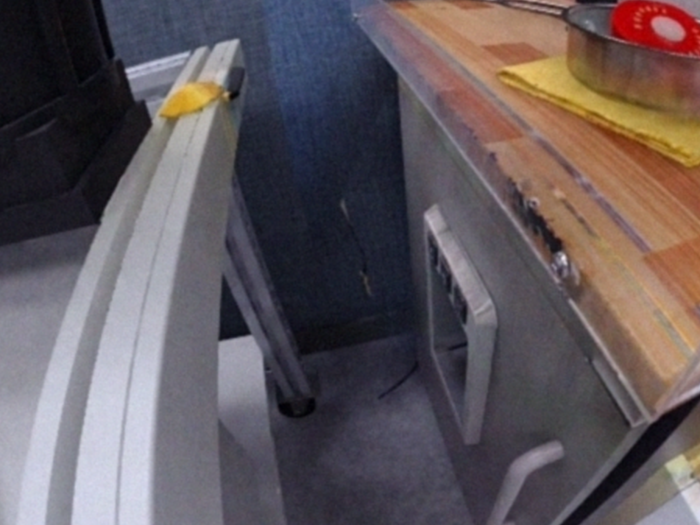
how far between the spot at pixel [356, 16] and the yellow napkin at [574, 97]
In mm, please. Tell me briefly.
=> They're about 241 millimeters apart.
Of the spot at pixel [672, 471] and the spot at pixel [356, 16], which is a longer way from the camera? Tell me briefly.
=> Looks like the spot at pixel [356, 16].
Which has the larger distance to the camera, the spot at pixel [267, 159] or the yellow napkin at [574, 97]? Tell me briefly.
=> It would be the spot at pixel [267, 159].
